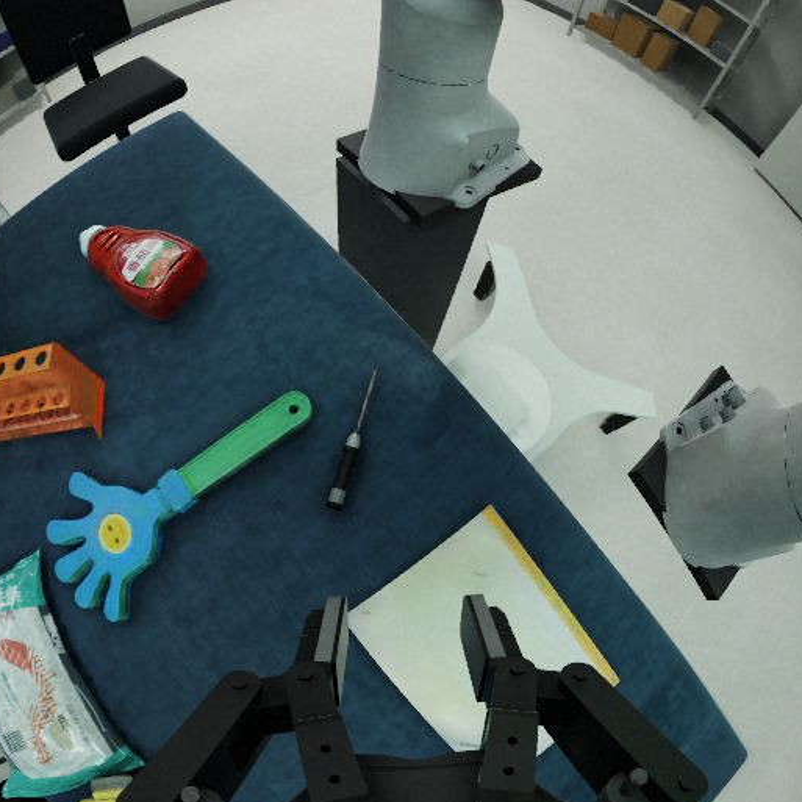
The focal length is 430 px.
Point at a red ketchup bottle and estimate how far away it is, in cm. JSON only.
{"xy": [174, 266], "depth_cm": 34.1}
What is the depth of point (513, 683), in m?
0.099
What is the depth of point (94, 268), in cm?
35.4
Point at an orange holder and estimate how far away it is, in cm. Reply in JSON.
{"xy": [52, 382], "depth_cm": 28.4}
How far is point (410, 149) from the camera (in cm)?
37.9
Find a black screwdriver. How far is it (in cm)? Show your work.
Pixel: (349, 458)
Edges: (333, 510), (375, 367)
Size in pixels = √((375 − 333)² + (510 − 367)²) = 149 px
Actual size ≈ 12.6 cm
Distance = focal length × actual size ÷ size in pixels = 430 × 12.6 ÷ 149 = 36.4 cm
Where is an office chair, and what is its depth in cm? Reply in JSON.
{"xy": [107, 16], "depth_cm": 76.9}
